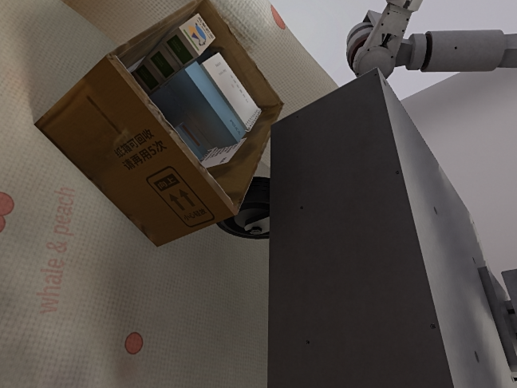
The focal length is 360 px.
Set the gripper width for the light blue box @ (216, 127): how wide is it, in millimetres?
58

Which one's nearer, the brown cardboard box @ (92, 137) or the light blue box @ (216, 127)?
brown cardboard box

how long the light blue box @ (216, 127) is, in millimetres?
147

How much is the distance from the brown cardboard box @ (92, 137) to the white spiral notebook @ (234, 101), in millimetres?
261

